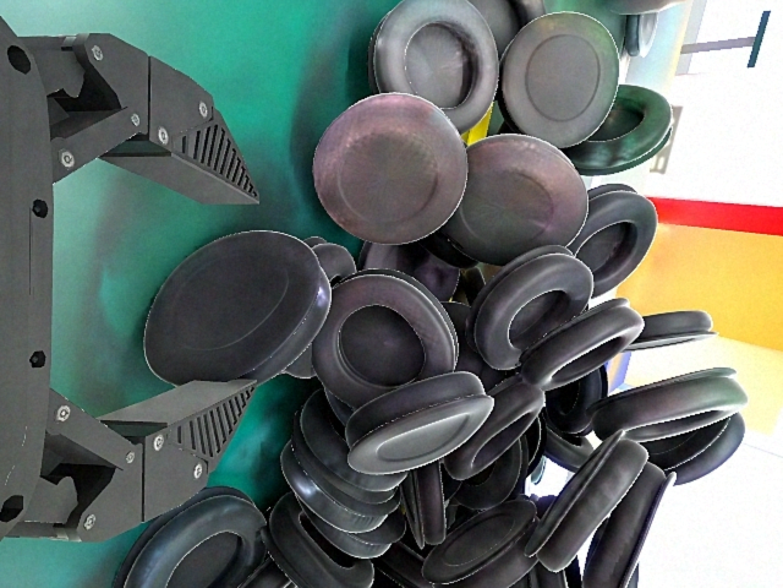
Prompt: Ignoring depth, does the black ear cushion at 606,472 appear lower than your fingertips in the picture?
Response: yes

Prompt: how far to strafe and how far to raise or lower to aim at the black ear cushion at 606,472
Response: right: 7.4 in and down: 3.9 in

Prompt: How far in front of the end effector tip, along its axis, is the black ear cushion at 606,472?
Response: 1.7 in

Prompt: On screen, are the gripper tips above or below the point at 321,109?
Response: below

